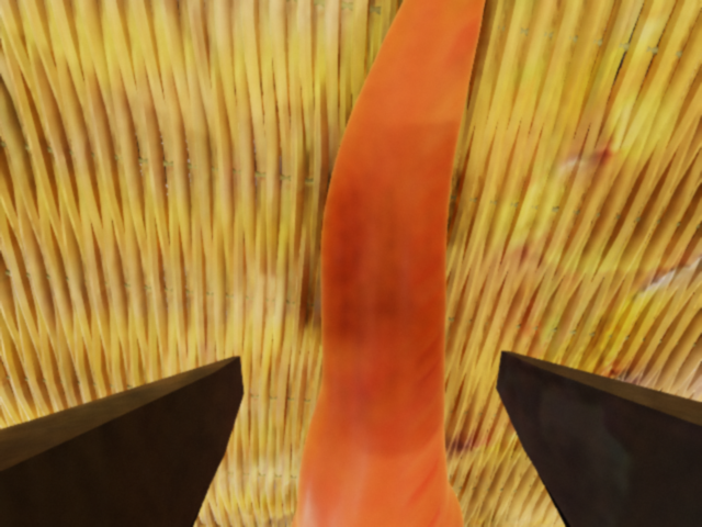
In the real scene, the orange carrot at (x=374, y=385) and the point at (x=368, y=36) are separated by 2.9in, point to point.
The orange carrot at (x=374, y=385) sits 2.6in from the camera.
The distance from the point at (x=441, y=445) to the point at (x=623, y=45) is 3.9in.
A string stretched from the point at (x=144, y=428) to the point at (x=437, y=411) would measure 2.2in.
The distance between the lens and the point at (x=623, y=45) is 2.7in.
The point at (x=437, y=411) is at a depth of 2.8in.
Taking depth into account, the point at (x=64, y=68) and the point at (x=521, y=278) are 4.8in apart.
